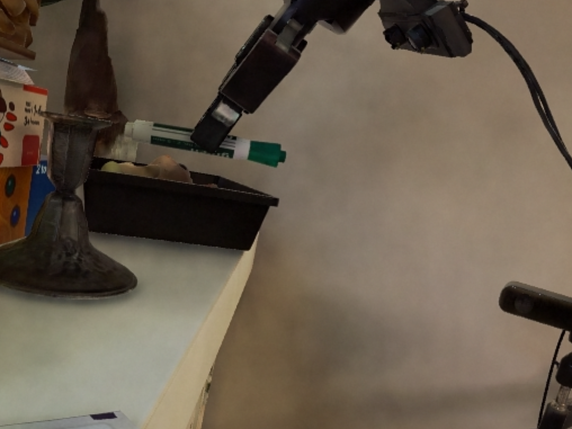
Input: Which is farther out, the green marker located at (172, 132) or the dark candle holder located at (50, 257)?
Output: the green marker
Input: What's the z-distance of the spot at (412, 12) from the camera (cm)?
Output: 38.2 cm
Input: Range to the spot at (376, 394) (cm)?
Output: 73.9 cm
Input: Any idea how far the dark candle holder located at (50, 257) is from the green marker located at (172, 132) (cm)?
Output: 16.5 cm
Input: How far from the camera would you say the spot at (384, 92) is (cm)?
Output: 69.7 cm
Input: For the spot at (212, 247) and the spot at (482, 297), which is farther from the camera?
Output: the spot at (482, 297)
